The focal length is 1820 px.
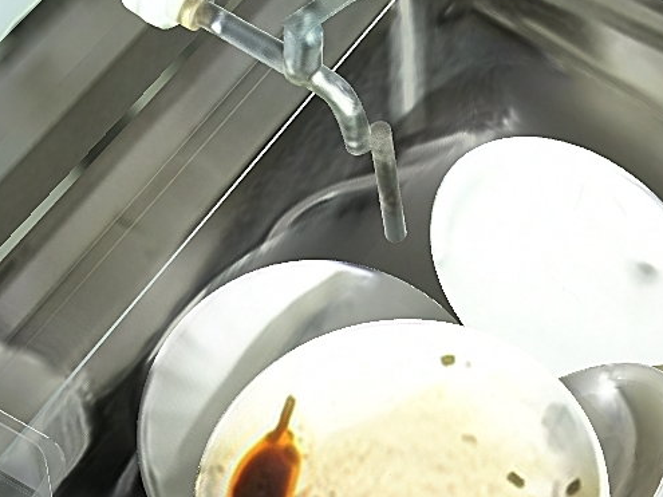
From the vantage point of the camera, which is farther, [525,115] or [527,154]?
[525,115]

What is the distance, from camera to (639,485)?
1117 mm

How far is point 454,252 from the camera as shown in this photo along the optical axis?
1.247 m

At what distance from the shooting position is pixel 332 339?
1.184 meters

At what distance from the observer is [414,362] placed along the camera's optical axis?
3.841 ft

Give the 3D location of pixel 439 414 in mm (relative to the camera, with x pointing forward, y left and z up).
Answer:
(1156, -69, -105)

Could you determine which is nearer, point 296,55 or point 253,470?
point 296,55

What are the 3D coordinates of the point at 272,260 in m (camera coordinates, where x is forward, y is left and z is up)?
(1.349, 0.043, -0.009)

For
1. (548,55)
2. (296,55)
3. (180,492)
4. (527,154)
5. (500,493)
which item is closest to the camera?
(296,55)

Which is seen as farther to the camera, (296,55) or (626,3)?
(626,3)

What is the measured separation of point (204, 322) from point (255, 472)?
15.5 cm

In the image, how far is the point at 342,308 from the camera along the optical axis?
1.294 metres

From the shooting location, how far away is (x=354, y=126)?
3.449 ft

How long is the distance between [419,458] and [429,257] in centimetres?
39.6

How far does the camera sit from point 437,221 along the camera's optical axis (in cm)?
124.6

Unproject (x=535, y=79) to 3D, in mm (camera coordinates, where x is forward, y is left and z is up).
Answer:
(1475, -166, 137)

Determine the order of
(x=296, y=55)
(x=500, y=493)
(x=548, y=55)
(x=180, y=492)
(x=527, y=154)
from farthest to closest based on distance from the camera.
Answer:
(x=548, y=55) → (x=527, y=154) → (x=180, y=492) → (x=500, y=493) → (x=296, y=55)

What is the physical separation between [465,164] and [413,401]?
197 mm

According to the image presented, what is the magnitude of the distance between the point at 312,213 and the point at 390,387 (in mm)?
238

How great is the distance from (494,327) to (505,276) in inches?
2.19

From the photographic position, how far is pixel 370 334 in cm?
118.1

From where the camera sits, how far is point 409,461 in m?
1.141

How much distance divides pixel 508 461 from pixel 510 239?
214 mm
